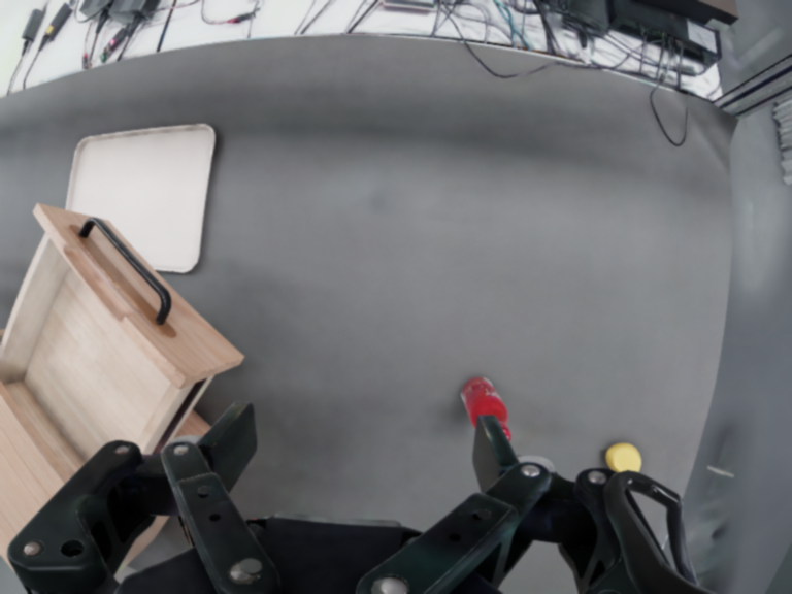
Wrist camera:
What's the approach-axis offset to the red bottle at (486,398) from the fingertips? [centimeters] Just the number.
33.6

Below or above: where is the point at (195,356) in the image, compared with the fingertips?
above

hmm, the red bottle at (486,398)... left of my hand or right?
right

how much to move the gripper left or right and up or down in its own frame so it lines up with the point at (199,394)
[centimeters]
left by 22.7 / down by 11.0

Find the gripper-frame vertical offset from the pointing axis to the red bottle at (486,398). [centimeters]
down by 14.1

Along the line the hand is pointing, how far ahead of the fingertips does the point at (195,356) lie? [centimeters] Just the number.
21.4

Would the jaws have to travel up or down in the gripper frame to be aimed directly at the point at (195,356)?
down

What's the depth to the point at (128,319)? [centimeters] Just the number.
33.2

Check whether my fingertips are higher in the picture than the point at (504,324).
no

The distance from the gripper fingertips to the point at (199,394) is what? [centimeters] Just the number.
35.9

